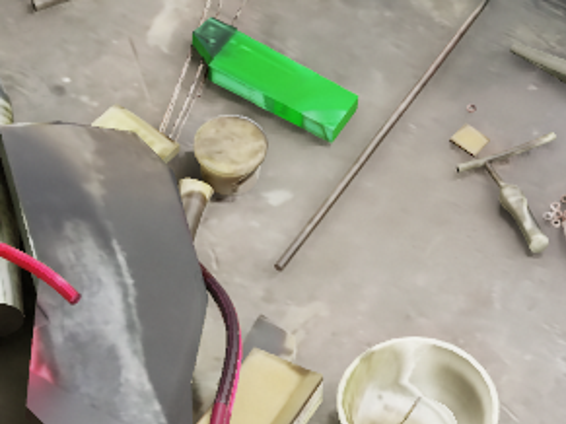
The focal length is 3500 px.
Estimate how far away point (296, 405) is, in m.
1.46
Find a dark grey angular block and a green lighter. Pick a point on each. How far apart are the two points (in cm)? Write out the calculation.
Dark grey angular block: at (141, 263), depth ≈ 147.8 cm
Green lighter: at (251, 59), depth ≈ 158.1 cm
Difference in the image plane ≈ 10.3 cm
Depth difference = 158.1 − 147.8 = 10.3 cm
Total distance = √(difference in the image plane² + depth difference²) = √(10.3² + 10.3²) = 14.6 cm
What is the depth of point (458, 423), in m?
1.49
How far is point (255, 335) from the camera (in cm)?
150.7
